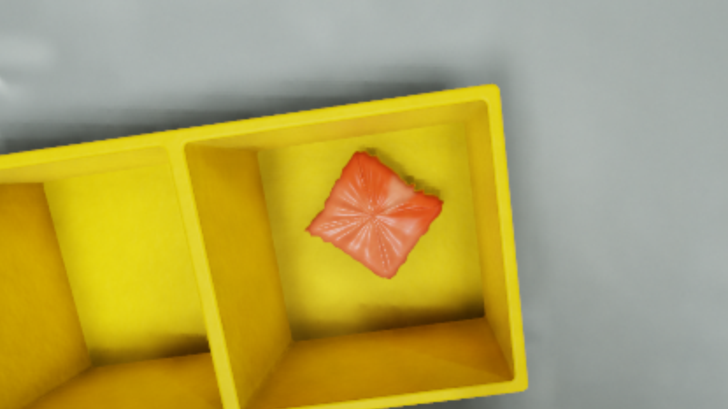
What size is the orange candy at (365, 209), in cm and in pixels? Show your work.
Physical span ≈ 2.1 cm
Opposite edges: (332, 187), (416, 243)
Span in pixels = sqrt((416 - 332)^2 + (243 - 187)^2) = 101 px
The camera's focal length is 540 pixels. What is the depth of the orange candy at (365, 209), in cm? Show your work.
Depth = focal length * physical span / span in pixels = 540 * 2.1 / 101 = 11.2 cm
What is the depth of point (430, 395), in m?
0.089
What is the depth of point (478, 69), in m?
0.117
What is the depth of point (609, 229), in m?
0.123
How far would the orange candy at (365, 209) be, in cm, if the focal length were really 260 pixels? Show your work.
Depth = focal length * physical span / span in pixels = 260 * 2.1 / 101 = 5.4 cm
